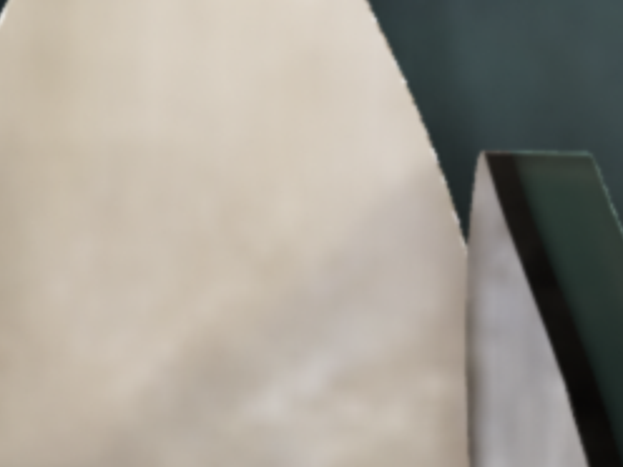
Input: Could you tell me how far apart pixel [423, 405] and the spoon @ [267, 445] really are, in inches? Return JSON.
Output: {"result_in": 0.4}
Input: Tell me the distance from the viewpoint to pixel [212, 433]. Answer in inches. Return JSON.
Output: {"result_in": 5.3}
Input: Determine whether the spoon @ [267, 445] is positioned at a distance of less than 7 inches from the camera. Return JSON.
Output: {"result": true}
Input: What's the distance to pixel [282, 104] from the camera position, in inches? Return JSON.
Output: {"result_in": 5.2}
Input: How far away from the viewer does pixel [300, 222] sit, in inches? Return JSON.
Output: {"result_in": 5.3}
Input: Please report the distance between the lens and pixel [360, 89]. Answer in inches. Return JSON.
Output: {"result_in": 5.2}
